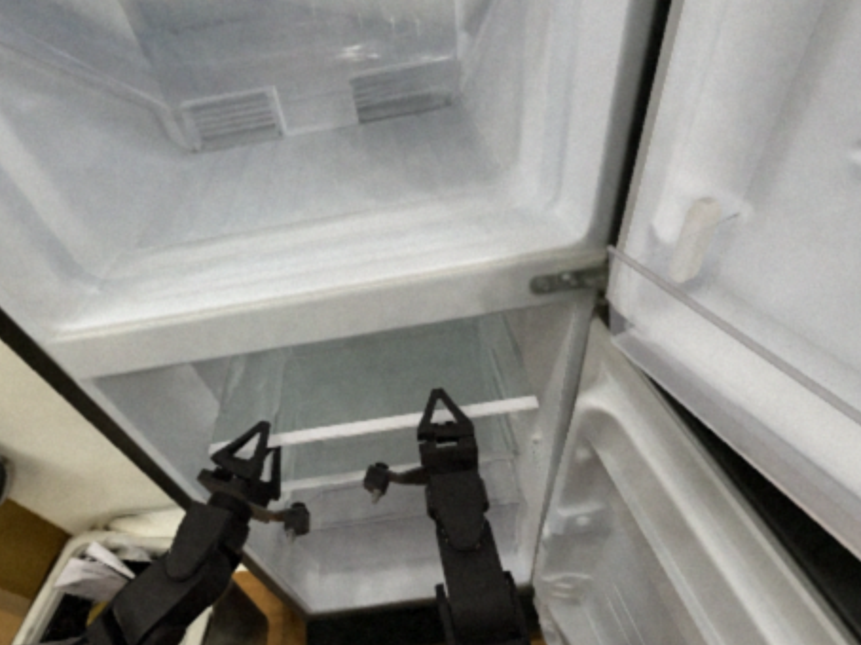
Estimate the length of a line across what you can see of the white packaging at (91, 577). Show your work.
Physical size ≈ 9.2 cm
Edge pixels: (73, 595), (113, 556)
Size in the image = √((113 - 73)² + (595 - 556)²) = 56 px
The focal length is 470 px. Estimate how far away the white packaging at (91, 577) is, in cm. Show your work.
Depth = focal length · physical size / size in the image = 470 · 9.2 / 56 = 77.2 cm
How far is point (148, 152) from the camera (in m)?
0.560
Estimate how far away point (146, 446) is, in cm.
53.6
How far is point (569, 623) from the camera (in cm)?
68.8
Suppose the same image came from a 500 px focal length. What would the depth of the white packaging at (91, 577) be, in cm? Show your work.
Depth = focal length · physical size / size in the image = 500 · 9.2 / 56 = 82.1 cm
